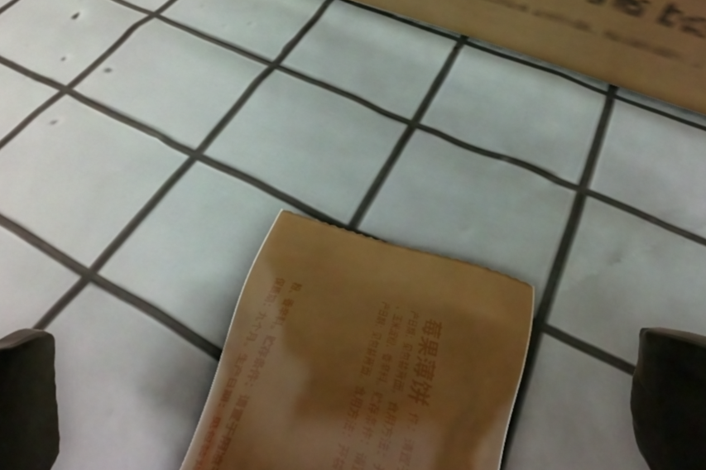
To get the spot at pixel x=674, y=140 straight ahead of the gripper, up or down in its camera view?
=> up
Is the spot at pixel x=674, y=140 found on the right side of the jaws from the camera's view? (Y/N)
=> Y
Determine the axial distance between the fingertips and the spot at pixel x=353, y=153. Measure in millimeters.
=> about 62 millimeters
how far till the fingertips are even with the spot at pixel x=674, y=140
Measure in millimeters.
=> about 64 millimeters
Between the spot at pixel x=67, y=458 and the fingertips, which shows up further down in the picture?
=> the spot at pixel x=67, y=458
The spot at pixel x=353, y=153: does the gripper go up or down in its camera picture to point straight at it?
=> up
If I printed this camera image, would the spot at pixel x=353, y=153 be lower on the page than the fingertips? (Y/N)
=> N
